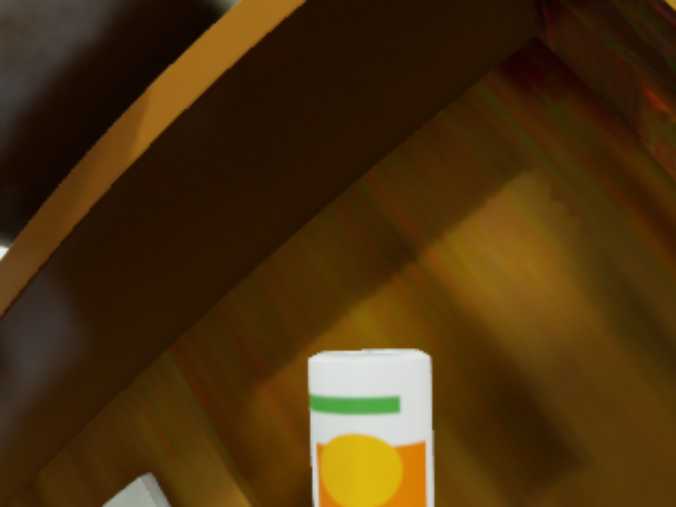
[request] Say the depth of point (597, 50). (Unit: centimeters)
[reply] 16.8 cm.
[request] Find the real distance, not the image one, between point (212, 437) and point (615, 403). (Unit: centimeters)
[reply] 15.9 cm.
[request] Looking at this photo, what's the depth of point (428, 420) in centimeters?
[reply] 16.6 cm.
